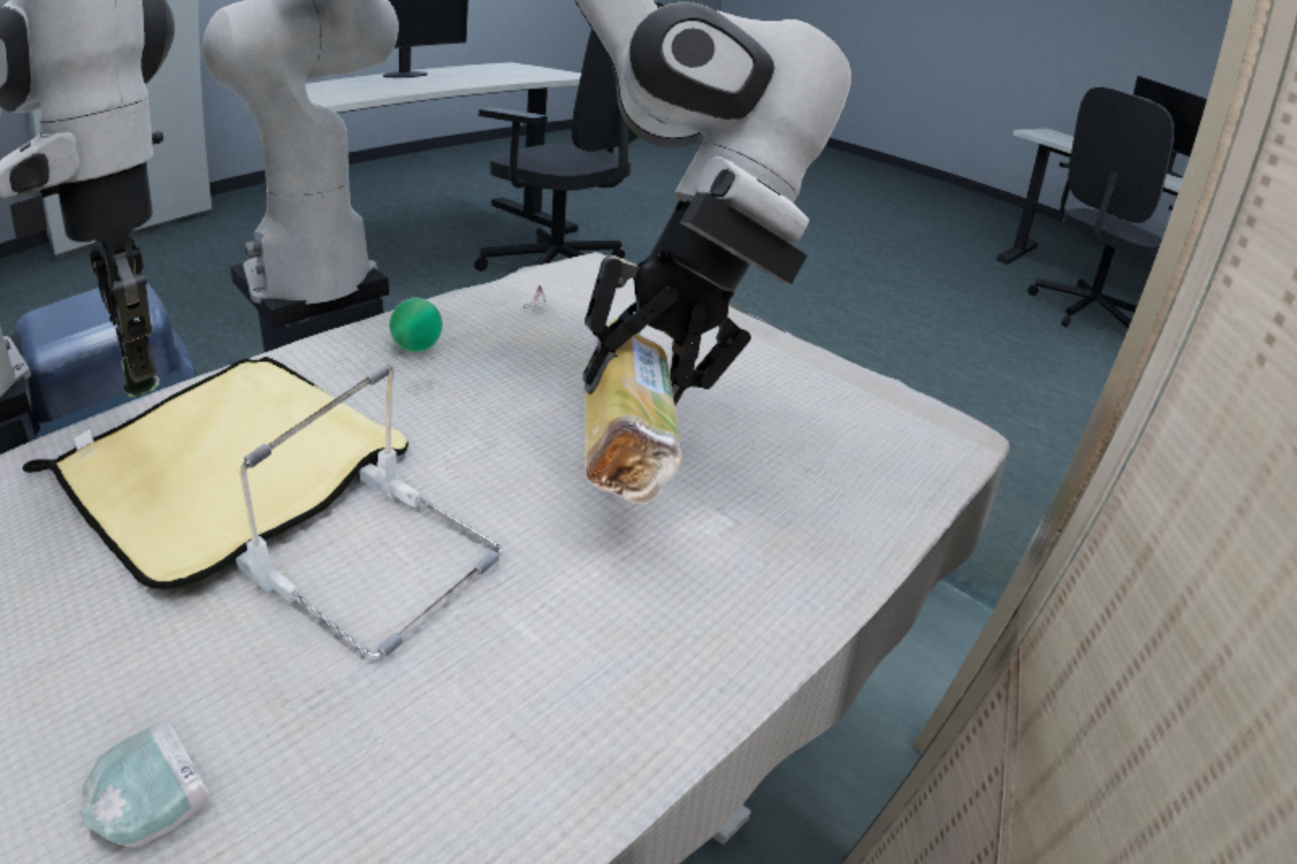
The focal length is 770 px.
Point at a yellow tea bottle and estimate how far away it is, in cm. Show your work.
Pixel: (630, 398)
Opposite edges: (584, 418), (676, 418)
Size in the image = 676 - 584 = 92 px
True size ≈ 7.1 cm
Distance = focal length * true size / size in the image = 770 * 7.1 / 92 = 59.4 cm
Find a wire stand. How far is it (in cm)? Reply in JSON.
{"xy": [256, 564], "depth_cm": 49.5}
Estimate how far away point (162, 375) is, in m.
0.848
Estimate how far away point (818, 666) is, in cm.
51.6
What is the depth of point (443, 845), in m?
0.369
